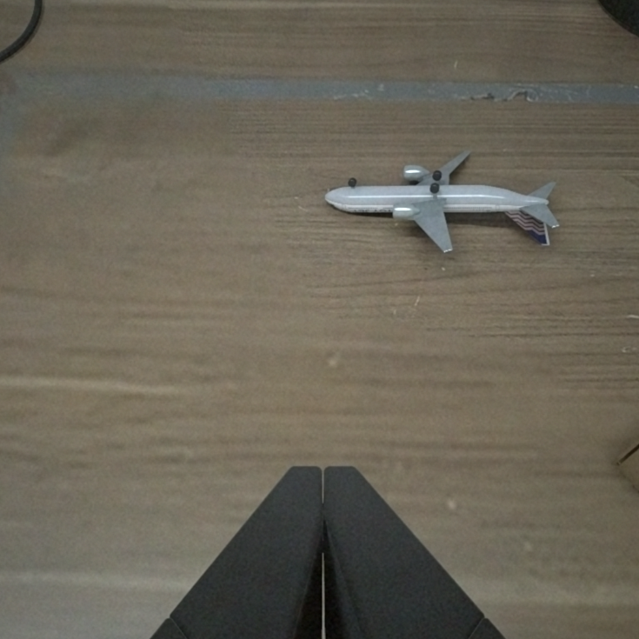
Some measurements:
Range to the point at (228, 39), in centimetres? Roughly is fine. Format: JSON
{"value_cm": 56}
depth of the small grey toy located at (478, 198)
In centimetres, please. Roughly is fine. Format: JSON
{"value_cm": 44}
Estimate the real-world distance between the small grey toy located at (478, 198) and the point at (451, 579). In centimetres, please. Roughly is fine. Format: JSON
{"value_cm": 40}
